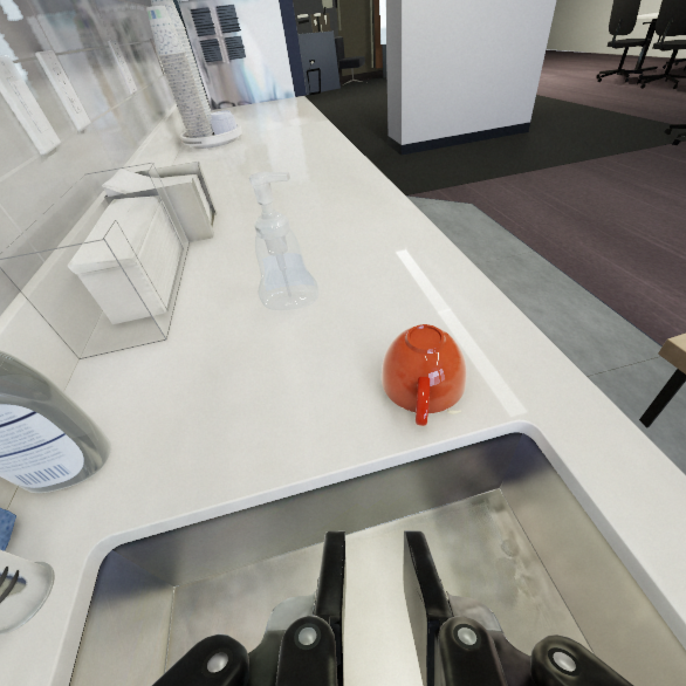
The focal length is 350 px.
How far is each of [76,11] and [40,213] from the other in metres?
0.613

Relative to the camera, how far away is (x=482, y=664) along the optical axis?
7.4 centimetres

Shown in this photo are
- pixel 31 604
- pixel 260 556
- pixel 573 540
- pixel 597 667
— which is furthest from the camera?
pixel 260 556

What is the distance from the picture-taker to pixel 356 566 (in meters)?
0.420

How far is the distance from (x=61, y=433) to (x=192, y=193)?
1.629 ft

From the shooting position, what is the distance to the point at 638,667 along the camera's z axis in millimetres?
286

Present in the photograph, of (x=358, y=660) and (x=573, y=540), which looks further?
(x=358, y=660)

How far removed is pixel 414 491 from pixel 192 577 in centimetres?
27.6

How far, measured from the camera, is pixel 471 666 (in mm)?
74

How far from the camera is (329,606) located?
9.2 centimetres

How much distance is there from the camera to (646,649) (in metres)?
0.271

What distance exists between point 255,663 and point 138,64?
151.8cm

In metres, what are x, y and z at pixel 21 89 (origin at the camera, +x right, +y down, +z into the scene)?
(-0.451, -0.358, 0.495)

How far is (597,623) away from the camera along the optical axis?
325mm

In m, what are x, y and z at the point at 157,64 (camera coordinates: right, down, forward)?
(-0.703, -1.062, 1.323)

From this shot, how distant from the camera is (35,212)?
48.6 cm

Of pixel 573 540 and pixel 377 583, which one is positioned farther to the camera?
pixel 377 583

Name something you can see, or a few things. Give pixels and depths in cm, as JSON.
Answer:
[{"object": "clear holder", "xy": [63, 280], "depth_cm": 41.3}, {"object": "red mug", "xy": [431, 370], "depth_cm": 33.7}, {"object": "napkin holder", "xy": [193, 215], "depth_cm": 68.3}, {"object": "clear pump soap bottle", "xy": [282, 274], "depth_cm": 47.4}]
